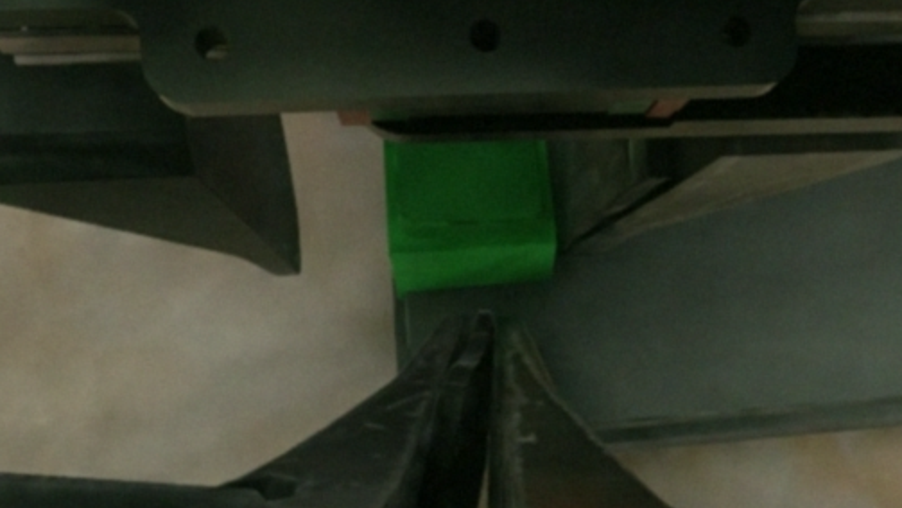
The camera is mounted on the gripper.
**Question:** How far does the TCP still need to travel forward to reach the level of the spot at x=777, y=340? In mm, please. Digits only.
**Answer:** 13

**Question:** Tell me the distance from the camera to the spot at x=402, y=236. In mm, please. Digits only.
**Answer:** 152

**Question:** Quick one: is the spot at x=402, y=236 leftward of the tool tip? Answer yes or no.
**Answer:** Yes

**Question:** Looking at the gripper, is the spot at x=777, y=340 off to its left or its right?
**Answer:** right

